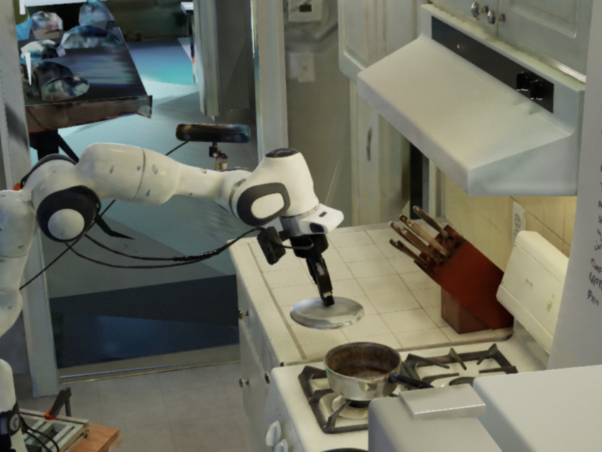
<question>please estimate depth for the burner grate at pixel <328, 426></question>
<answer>2.37 m</answer>
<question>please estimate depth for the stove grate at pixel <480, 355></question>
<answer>2.67 m</answer>
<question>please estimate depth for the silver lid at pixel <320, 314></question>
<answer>2.57 m</answer>
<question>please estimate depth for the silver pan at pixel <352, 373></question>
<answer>2.54 m</answer>
